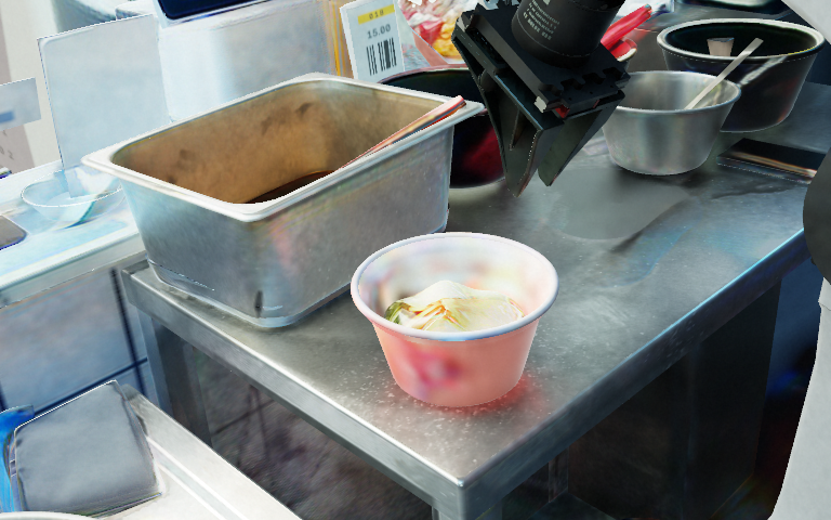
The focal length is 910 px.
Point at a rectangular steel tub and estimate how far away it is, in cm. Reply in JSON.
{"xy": [201, 213], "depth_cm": 80.9}
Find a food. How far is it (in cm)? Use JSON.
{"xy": [449, 291], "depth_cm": 75.7}
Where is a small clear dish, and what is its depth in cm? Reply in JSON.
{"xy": [48, 198], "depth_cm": 107.2}
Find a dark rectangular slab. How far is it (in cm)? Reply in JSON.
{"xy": [753, 161], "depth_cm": 108.9}
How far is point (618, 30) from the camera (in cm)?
118.3
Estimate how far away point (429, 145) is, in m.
0.915
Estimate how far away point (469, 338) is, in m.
0.657
